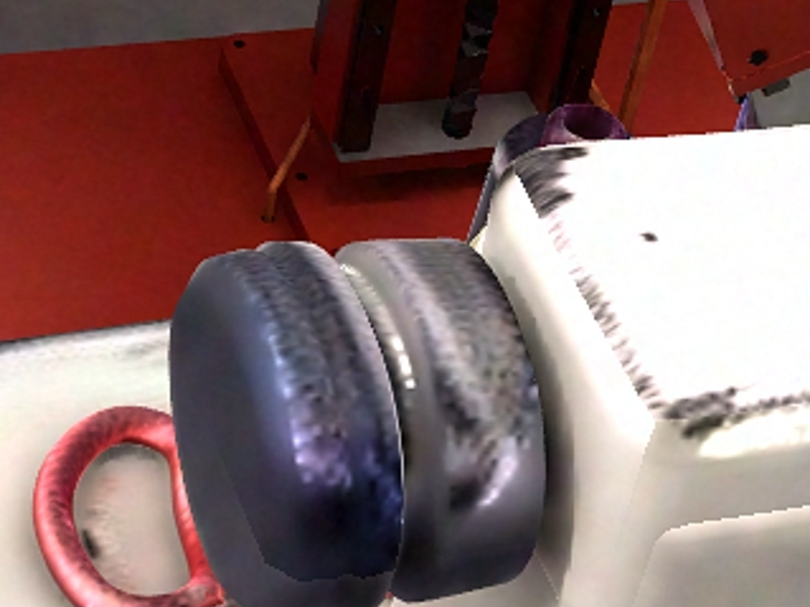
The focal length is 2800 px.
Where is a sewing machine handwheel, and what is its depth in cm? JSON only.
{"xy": [356, 372], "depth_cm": 55.9}
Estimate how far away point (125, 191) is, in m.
1.469
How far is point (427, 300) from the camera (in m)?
0.577
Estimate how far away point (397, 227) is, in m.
1.477
